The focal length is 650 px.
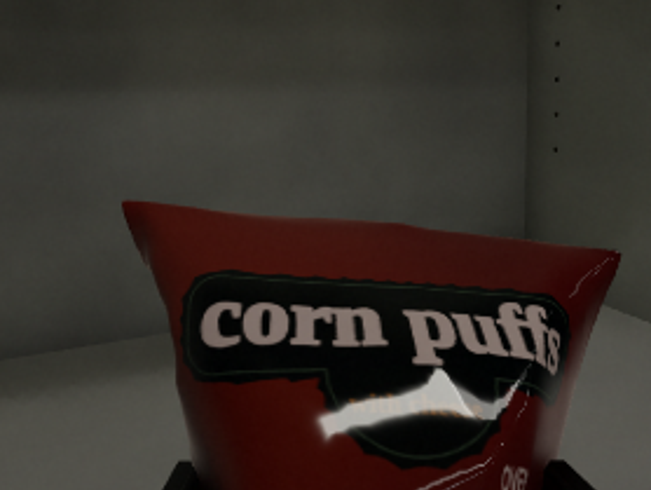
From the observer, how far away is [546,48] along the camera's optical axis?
58.2 centimetres

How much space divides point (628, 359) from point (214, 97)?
1.166 feet

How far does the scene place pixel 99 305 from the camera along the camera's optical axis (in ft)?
1.64

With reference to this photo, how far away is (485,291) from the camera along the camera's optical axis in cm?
15.6

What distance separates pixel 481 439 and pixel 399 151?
46.2cm

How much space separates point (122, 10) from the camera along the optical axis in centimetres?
45.6

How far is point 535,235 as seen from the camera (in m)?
0.64

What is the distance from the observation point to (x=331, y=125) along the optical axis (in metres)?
0.54

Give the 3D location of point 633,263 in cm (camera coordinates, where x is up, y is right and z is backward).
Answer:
(-1.2, 24.9, -53.5)

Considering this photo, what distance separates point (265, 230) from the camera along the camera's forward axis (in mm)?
167

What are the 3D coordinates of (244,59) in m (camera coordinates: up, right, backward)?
(0.149, -0.064, -0.500)

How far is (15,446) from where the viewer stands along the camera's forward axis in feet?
1.21

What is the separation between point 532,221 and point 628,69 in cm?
17.9

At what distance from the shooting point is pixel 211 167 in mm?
509

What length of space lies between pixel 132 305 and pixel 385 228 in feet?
1.23

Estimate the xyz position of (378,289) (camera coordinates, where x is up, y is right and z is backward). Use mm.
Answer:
(-9, 12, -151)
